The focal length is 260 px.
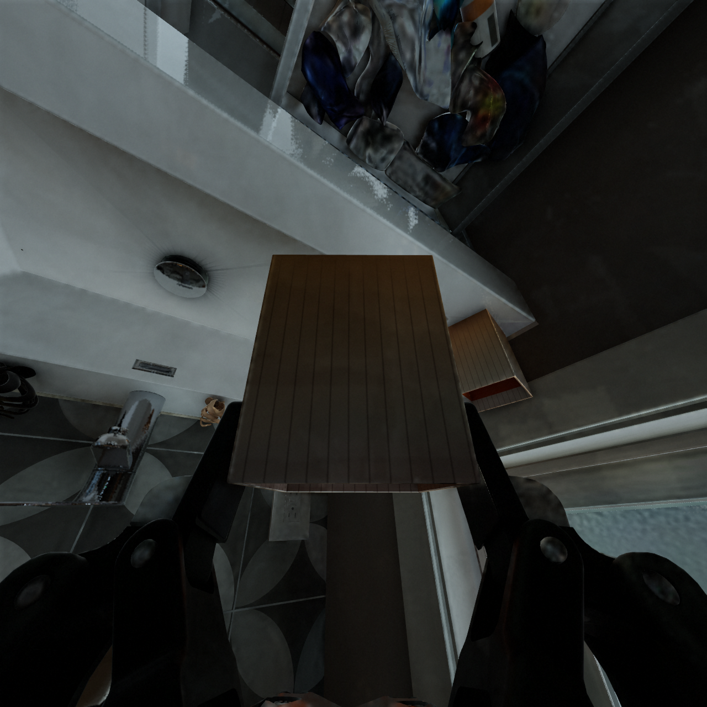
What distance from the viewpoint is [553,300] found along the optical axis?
29.6 centimetres

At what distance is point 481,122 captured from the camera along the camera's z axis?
0.309m

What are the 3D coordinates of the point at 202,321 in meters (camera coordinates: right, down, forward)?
(-0.266, -0.056, 0.465)

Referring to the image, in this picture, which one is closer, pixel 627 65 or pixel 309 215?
pixel 309 215

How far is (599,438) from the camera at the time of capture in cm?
24.8

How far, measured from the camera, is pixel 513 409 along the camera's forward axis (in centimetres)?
29.1

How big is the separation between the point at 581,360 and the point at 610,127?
0.274 metres

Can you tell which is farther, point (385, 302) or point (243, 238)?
point (243, 238)

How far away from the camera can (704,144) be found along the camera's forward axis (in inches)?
8.97

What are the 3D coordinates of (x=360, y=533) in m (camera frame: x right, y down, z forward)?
(0.013, 0.310, 0.452)

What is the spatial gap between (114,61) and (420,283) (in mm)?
185

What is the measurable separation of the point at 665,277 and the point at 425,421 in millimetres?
298

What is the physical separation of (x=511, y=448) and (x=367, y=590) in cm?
32.1

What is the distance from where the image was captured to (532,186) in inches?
14.21

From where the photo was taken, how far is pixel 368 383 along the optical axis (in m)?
0.085

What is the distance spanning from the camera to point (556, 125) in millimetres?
308

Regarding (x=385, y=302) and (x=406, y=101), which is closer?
(x=385, y=302)
